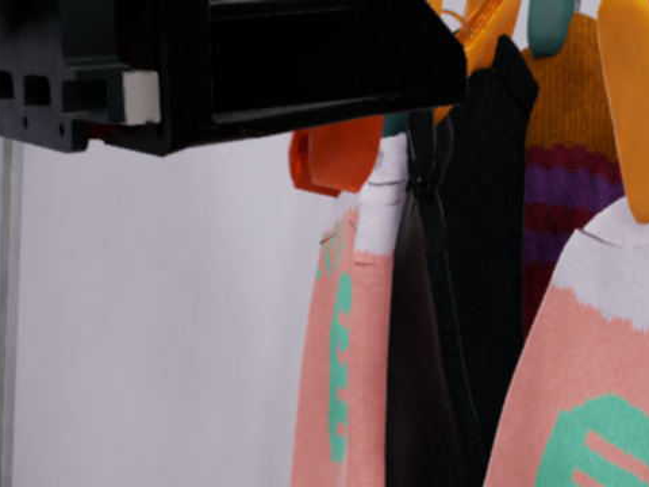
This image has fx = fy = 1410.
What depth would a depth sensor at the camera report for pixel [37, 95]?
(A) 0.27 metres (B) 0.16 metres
A
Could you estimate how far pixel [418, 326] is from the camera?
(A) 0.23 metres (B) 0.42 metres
B
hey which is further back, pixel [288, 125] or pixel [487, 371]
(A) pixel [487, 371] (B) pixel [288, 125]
A
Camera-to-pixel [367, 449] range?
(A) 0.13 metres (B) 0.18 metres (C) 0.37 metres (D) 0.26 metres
C
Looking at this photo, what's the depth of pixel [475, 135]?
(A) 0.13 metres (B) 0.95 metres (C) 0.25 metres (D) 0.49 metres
D
